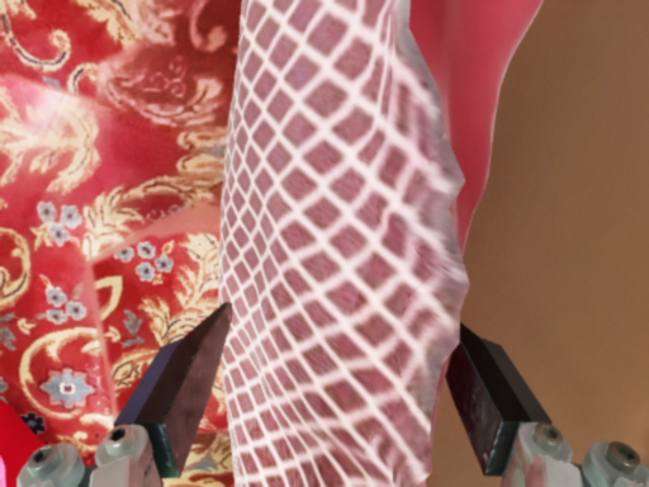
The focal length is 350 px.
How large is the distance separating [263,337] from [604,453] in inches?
4.50

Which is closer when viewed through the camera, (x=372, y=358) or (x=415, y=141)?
(x=415, y=141)

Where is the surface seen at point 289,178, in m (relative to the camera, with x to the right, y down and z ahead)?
(-0.012, -0.022, 0.118)

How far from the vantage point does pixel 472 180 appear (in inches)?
4.27

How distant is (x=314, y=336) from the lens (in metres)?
0.12

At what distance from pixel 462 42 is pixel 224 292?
15.1 centimetres

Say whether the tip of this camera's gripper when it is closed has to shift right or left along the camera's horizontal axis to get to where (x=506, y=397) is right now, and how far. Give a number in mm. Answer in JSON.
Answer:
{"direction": "right", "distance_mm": 43}

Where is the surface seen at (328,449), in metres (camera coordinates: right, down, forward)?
(0.002, 0.077, 0.130)

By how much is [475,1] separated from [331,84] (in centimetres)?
4.6

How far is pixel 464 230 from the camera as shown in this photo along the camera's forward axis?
0.11m

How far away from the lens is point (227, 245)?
6.93 inches

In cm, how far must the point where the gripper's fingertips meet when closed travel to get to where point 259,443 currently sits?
8.4

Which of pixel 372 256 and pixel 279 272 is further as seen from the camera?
pixel 279 272

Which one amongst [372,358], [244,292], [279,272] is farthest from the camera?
[244,292]

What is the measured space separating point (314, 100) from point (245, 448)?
0.17 metres

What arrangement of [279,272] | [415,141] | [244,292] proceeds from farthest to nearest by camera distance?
[244,292], [279,272], [415,141]

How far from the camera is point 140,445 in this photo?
0.242 ft

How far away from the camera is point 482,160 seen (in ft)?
0.36

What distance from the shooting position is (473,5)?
0.10 meters

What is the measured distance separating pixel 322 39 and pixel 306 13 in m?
0.01

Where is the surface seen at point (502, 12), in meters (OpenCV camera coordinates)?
(0.055, -0.071, 0.107)

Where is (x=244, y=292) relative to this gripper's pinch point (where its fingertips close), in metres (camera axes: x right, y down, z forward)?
(-0.040, 0.000, 0.023)

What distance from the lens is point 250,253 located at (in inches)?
6.23

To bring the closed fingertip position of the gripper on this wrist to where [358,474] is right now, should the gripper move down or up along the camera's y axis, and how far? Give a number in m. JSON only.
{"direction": "down", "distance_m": 0.057}

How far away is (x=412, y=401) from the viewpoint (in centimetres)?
9.8

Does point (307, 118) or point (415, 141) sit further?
point (307, 118)
